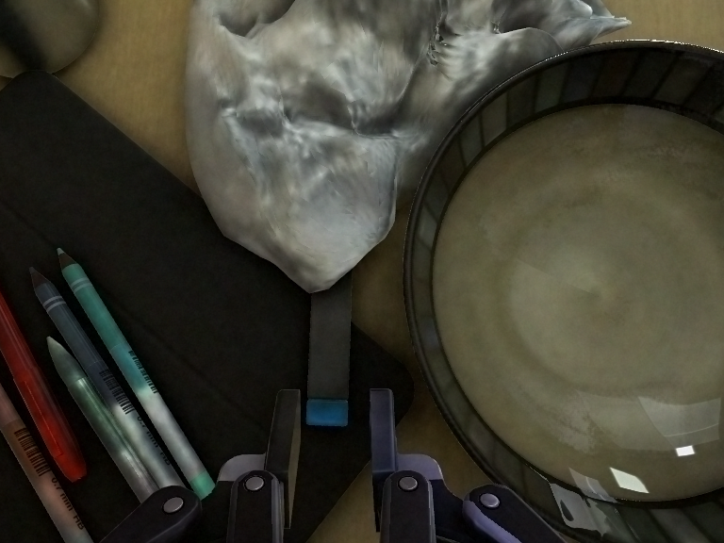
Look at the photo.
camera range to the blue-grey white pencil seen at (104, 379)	216 millimetres
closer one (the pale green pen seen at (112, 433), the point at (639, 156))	The pale green pen seen at (112, 433)
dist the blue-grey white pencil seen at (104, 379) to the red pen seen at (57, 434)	28 millimetres
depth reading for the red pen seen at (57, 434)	209 millimetres
